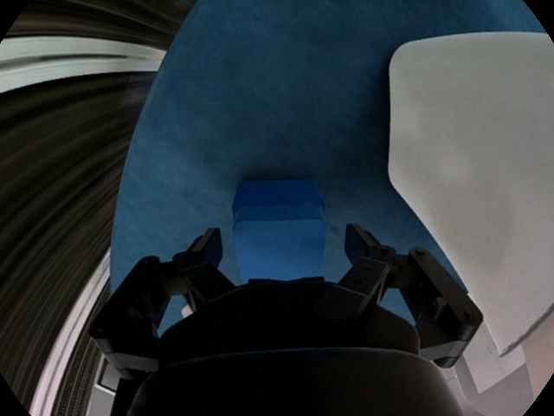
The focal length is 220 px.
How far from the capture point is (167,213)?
0.637 ft

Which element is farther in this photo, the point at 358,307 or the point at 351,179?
the point at 351,179

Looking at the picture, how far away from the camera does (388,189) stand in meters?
0.188

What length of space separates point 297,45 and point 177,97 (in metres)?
0.095

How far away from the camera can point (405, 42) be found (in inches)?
4.65

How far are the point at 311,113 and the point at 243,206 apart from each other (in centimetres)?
8.4

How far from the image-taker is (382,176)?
18.1 centimetres

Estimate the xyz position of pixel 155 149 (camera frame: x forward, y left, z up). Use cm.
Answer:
(16.1, 10.1, 4.9)

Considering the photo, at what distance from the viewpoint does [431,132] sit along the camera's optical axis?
9.8cm

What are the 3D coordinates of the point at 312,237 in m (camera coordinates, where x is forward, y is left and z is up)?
(0.143, -0.023, -0.019)

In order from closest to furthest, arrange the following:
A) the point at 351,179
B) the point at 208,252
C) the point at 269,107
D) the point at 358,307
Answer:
the point at 358,307 → the point at 208,252 → the point at 269,107 → the point at 351,179

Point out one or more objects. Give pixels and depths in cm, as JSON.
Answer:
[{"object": "blue block", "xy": [293, 250], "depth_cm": 14.9}]

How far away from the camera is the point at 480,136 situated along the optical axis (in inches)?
2.41

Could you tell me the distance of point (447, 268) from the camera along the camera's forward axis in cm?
26.1

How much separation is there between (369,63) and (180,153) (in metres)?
0.163

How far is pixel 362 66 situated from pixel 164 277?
18.6 centimetres

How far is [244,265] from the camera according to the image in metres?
0.155
